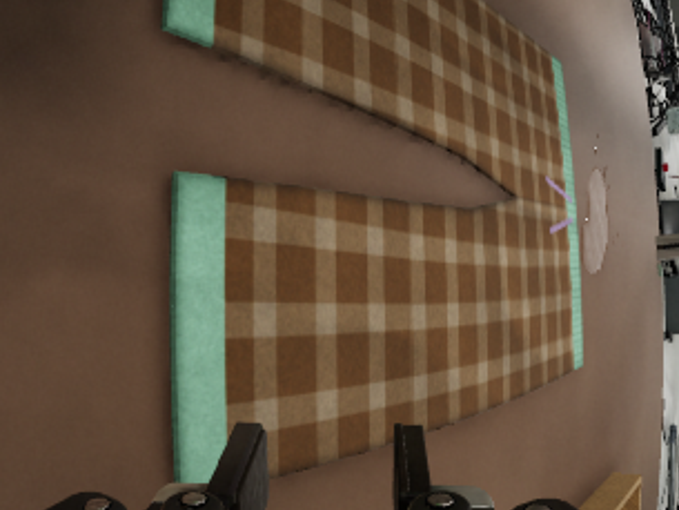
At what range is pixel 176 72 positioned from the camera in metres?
0.239

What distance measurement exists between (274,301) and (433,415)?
14.7 centimetres

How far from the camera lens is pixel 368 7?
338 mm

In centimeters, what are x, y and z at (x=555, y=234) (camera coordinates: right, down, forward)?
(19.3, -1.9, 54.9)

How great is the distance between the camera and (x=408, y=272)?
35.2cm

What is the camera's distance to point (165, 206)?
0.764 ft

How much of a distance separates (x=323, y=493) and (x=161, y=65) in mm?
206

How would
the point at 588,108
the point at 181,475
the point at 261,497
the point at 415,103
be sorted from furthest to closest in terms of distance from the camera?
the point at 588,108 > the point at 415,103 > the point at 181,475 > the point at 261,497

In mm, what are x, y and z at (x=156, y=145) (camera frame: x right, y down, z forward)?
(-69, -41, 231)

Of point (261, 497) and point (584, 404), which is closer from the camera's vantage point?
point (261, 497)

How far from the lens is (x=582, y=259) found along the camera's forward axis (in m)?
0.626

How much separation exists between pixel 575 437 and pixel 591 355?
0.096 metres

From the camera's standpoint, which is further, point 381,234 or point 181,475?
point 381,234

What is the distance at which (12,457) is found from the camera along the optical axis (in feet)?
0.578

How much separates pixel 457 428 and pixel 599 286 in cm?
36.4

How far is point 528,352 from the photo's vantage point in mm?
484

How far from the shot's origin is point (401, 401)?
1.113 feet
